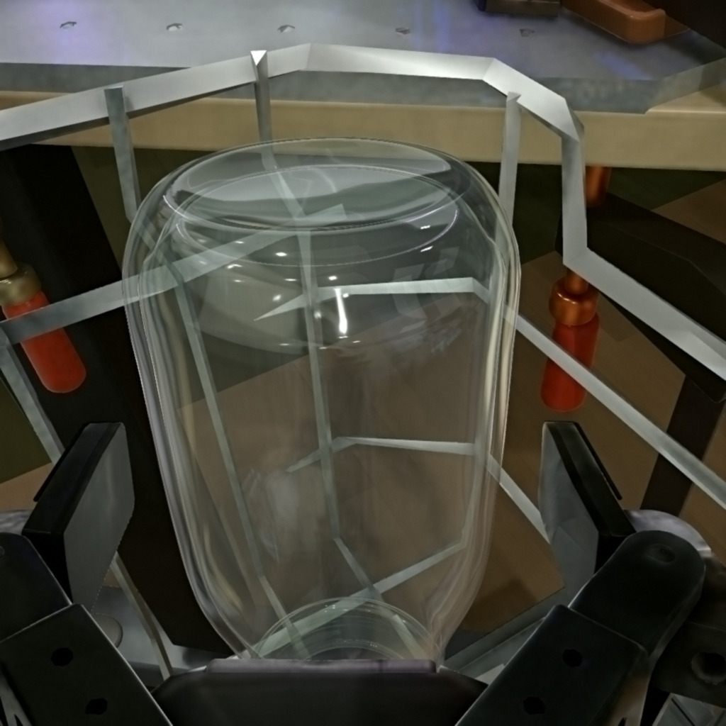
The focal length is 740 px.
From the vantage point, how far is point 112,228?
142.6 cm

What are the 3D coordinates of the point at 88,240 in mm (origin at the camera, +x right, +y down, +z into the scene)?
(-147, -65, 395)

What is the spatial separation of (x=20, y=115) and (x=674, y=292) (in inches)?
7.92

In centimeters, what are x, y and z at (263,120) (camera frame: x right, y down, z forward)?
(-2.3, -5.5, 16.8)

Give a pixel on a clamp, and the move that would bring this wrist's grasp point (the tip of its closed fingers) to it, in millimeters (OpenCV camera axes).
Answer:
(60, 353), offset (-145, -20, 199)

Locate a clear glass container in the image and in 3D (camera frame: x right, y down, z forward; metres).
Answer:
[374,257], at (0.002, -0.016, 0.112)

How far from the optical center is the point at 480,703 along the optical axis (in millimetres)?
82

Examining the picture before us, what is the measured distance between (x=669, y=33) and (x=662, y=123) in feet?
0.097

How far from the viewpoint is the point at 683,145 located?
0.718ft

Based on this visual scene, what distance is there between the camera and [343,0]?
25.7cm

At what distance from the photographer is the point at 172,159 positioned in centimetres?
158.5

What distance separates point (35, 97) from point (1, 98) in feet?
0.040

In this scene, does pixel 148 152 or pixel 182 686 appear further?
pixel 148 152

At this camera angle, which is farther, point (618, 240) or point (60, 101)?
point (618, 240)

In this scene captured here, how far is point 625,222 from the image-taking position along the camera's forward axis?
26.4cm

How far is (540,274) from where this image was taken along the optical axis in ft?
4.127

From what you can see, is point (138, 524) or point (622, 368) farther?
point (622, 368)

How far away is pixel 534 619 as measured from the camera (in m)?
0.639

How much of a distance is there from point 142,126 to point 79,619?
0.629 ft
